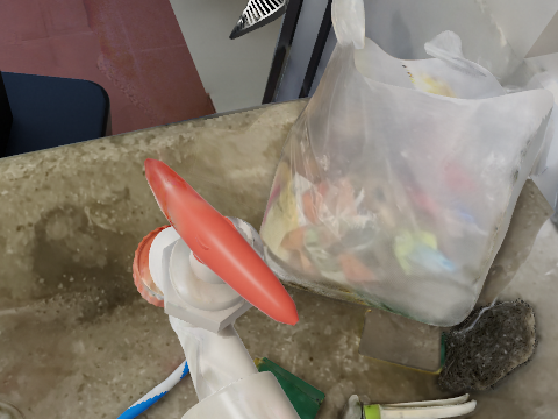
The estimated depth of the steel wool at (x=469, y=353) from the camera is 78.4 centimeters.
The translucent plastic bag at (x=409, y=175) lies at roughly 66.9 centimeters from the camera.
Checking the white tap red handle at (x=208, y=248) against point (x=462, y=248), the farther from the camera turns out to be point (x=462, y=248).
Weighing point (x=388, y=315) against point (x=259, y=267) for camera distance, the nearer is point (x=259, y=267).
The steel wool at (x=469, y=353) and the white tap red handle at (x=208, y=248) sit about 67.0 centimeters from each other.
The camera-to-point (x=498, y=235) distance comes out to 72.0 centimeters.
